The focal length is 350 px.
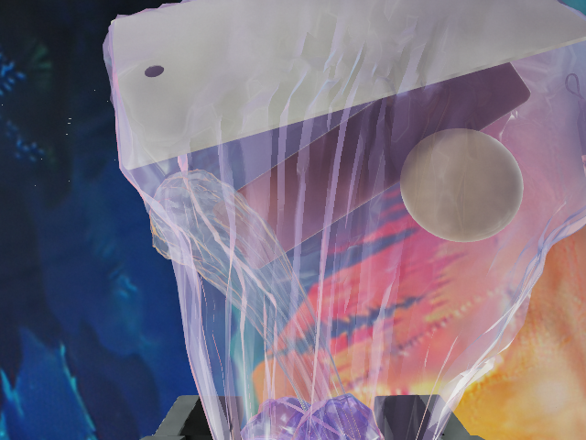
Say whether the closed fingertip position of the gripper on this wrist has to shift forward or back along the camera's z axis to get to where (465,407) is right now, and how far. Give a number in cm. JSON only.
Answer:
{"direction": "forward", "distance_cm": 14.4}

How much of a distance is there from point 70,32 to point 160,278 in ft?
0.55

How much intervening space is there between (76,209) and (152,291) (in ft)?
0.24

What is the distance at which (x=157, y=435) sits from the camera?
0.07 metres

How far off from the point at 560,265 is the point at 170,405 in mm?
267

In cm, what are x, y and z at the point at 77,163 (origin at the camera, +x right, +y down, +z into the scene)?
(-13.9, -3.6, 22.9)

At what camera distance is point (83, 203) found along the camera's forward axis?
230 millimetres

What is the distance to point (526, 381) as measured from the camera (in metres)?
0.23

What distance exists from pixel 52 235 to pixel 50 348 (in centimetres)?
7.5

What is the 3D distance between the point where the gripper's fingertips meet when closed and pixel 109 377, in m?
0.20

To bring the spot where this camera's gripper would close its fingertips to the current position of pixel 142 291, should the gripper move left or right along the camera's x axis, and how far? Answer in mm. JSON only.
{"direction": "left", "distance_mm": 102}

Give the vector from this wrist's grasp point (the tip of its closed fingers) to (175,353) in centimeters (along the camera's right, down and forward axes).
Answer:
(-8.1, 3.9, 14.7)

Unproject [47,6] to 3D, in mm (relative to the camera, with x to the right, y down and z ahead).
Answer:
(-156, -135, 226)

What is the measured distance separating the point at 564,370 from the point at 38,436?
0.35 meters

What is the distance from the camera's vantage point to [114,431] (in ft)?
0.77

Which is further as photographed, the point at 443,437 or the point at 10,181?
the point at 10,181

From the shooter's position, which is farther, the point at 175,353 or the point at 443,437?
the point at 175,353

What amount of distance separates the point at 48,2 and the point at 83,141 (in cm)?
9.0

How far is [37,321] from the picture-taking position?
0.23 m

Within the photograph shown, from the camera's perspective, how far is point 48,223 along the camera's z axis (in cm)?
23.1

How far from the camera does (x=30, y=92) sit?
22.8 cm

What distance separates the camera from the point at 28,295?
0.766ft

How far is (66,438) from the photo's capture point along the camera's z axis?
23.7 centimetres

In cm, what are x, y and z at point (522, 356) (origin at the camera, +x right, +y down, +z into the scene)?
(14.7, 8.7, 22.8)
